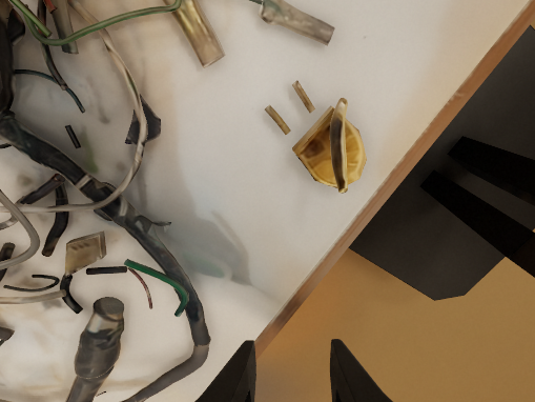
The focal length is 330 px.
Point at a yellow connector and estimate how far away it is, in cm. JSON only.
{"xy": [320, 154], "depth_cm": 18.4}
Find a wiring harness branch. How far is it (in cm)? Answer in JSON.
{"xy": [153, 248], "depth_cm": 20.4}
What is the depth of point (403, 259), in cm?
89.0
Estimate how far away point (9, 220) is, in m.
0.20
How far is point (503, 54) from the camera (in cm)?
17.7
